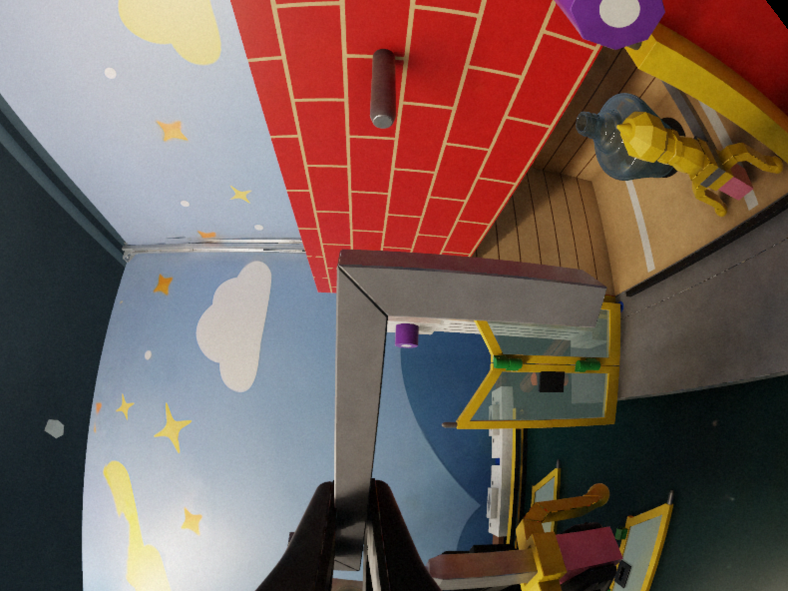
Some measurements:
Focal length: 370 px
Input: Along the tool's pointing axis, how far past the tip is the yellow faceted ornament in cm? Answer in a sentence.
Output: The yellow faceted ornament lies ahead of the gripper tips, along the gripper axis, by 9.2 cm.
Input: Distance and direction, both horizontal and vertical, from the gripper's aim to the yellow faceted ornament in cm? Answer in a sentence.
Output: Centering the claw on the yellow faceted ornament means moving it 14.2 cm right and 11.2 cm up.
